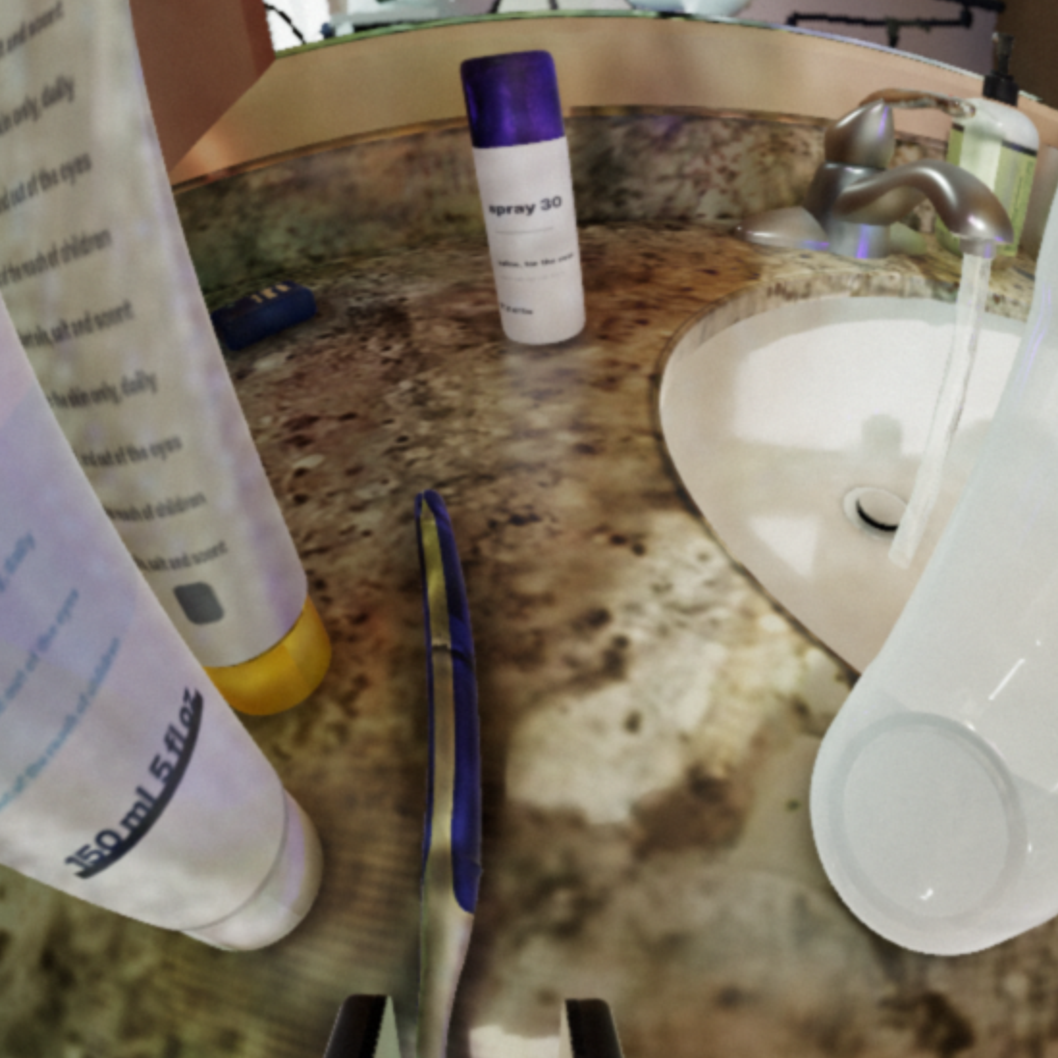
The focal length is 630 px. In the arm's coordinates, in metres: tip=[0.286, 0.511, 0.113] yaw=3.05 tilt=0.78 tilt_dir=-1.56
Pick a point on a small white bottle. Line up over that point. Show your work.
Small white bottle: pixel (532, 197)
Where the gripper would land: (492, 1045)
Error right in the image ≈ 0.022 m
Error up in the image ≈ 0.236 m
Image right, in the arm's axes = (cos(yaw), sin(yaw)) = (cos(3.05), sin(3.05)) = (-0.996, 0.091)
Image up, in the arm's axes = (-sin(yaw), cos(yaw)) = (-0.091, -0.996)
Move = error right × image right + error up × image up = 0.022 × (-0.996, 0.091) + 0.236 × (-0.091, -0.996) = (-0.043, -0.233) m
Target = tip + move = (0.286, 0.511) + (-0.043, -0.233) = (0.243, 0.278) m
Length of the move = √((-0.043)² + (-0.233)²) = 0.237 m
Lined up to begin with (within 0.02 m)? 0.237 ≥ 0.02, so no
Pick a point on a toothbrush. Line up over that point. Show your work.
Toothbrush: pixel (451, 717)
Where the gripper would land: (492, 1045)
Error right in the image ≈ -0.007 m
Error up in the image ≈ 0.061 m
Image right, in the arm's axes = (cos(yaw), sin(yaw)) = (cos(3.05), sin(3.05)) = (-0.996, 0.091)
Image up, in the arm's axes = (-sin(yaw), cos(yaw)) = (-0.091, -0.996)
Move = error right × image right + error up × image up = -0.007 × (-0.996, 0.091) + 0.061 × (-0.091, -0.996) = (0.001, -0.061) m
Target = tip + move = (0.286, 0.511) + (0.001, -0.061) = (0.287, 0.450) m
Length of the move = √(0.001² + (-0.061)²) = 0.061 m
Lined up to begin with (within 0.02 m)? 0.061 ≥ 0.02, so no
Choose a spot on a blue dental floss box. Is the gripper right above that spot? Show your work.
Blue dental floss box: pixel (263, 320)
Where the gripper would land: (492, 1045)
Error right in the image ≈ -0.112 m
Error up in the image ≈ 0.284 m
Image right, in the arm's axes = (cos(yaw), sin(yaw)) = (cos(3.05), sin(3.05)) = (-0.996, 0.091)
Image up, in the arm's axes = (-sin(yaw), cos(yaw)) = (-0.091, -0.996)
Move = error right × image right + error up × image up = -0.112 × (-0.996, 0.091) + 0.284 × (-0.091, -0.996) = (0.086, -0.293) m
Target = tip + move = (0.286, 0.511) + (0.086, -0.293) = (0.372, 0.218) m
Length of the move = √(0.086² + (-0.293)²) = 0.305 m
Lined up (within 0.02 m)? 0.305 ≥ 0.02, so no
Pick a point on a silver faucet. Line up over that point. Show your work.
Silver faucet: pixel (841, 191)
Where the gripper would land: (492, 1045)
Error right in the image ≈ 0.219 m
Error up in the image ≈ 0.376 m
Image right, in the arm's axes = (cos(yaw), sin(yaw)) = (cos(3.05), sin(3.05)) = (-0.996, 0.091)
Image up, in the arm's axes = (-sin(yaw), cos(yaw)) = (-0.091, -0.996)
Move = error right × image right + error up × image up = 0.219 × (-0.996, 0.091) + 0.376 × (-0.091, -0.996) = (-0.252, -0.355) m
Target = tip + move = (0.286, 0.511) + (-0.252, -0.355) = (0.034, 0.156) m
Length of the move = √((-0.252)² + (-0.355)²) = 0.435 m
Lined up to begin with (within 0.02 m)? 0.435 ≥ 0.02, so no
